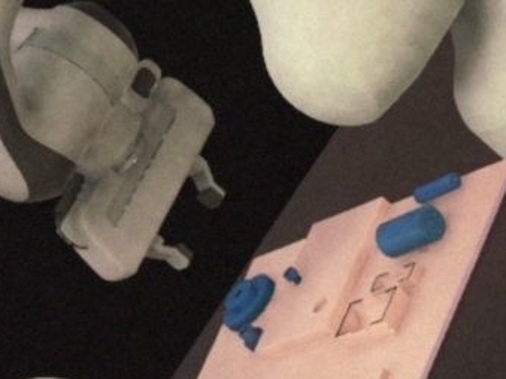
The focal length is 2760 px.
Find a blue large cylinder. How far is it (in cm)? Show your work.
Pixel: (397, 240)
Edges: (377, 245), (443, 218)
Span in pixels = sqrt((443 - 377)**2 + (245 - 218)**2) = 71 px
Real span ~ 6.5 cm
Distance = focal length * real span / span in pixels = 2760 * 6.5 / 71 = 252.7 cm
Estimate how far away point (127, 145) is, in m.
2.46
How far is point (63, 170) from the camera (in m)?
2.33
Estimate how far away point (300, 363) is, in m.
2.46
